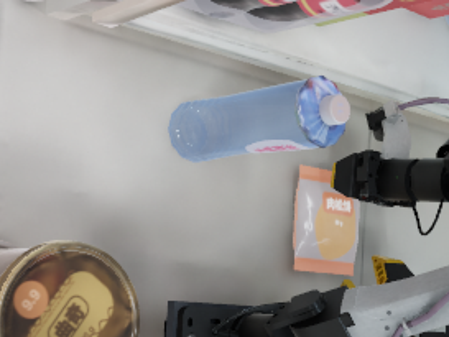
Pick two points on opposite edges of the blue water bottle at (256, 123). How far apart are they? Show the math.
Actual span ≈ 7.2 cm
Edges: (250, 90), (262, 152)
Span in pixels = √((262 - 250)² + (152 - 90)²) = 63 px
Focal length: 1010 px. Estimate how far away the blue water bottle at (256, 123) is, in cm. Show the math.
Depth = focal length · actual span / span in pixels = 1010 · 7.2 / 63 = 115.4 cm
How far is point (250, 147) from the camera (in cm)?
117.2
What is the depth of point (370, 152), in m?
1.33
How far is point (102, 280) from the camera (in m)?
0.98
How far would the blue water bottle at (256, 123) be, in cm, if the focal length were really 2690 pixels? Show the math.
Depth = focal length · actual span / span in pixels = 2690 · 7.2 / 63 = 307.4 cm
